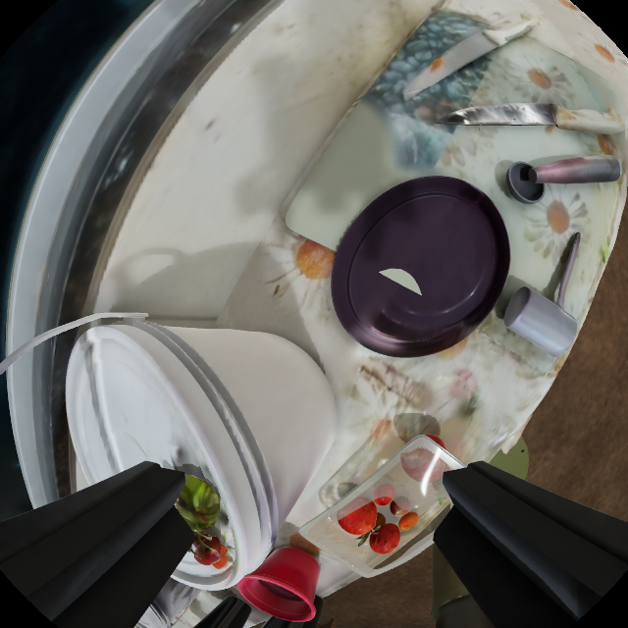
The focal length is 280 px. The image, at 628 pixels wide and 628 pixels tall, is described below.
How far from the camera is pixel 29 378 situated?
16.3 centimetres

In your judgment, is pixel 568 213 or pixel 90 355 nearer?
pixel 90 355

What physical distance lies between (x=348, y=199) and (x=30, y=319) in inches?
12.43

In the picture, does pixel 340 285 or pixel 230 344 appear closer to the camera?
pixel 230 344

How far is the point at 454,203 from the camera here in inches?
8.71

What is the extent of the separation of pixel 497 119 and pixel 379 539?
0.450 m

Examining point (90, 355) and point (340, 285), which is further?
point (340, 285)

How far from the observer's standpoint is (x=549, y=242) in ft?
0.632

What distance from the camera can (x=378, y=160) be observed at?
0.245 metres

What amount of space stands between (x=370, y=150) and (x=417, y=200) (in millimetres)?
74

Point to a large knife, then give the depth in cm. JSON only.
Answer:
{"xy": [510, 115], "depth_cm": 19.1}

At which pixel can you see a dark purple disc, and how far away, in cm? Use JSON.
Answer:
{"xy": [429, 243], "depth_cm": 23.2}

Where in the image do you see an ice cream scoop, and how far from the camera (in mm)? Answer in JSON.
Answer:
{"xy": [526, 191], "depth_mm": 196}

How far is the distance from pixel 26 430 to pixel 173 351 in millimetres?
276

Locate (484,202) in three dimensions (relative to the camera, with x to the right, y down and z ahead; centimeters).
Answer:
(15.3, -10.0, 20.5)

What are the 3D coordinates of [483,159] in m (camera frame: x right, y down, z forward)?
(0.168, -0.153, 0.211)

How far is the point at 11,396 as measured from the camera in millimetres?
149

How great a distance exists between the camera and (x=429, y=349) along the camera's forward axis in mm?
224

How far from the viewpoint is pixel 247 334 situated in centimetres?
22.5

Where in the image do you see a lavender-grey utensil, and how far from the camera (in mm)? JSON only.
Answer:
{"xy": [547, 322], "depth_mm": 165}

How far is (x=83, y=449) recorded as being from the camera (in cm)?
15.4
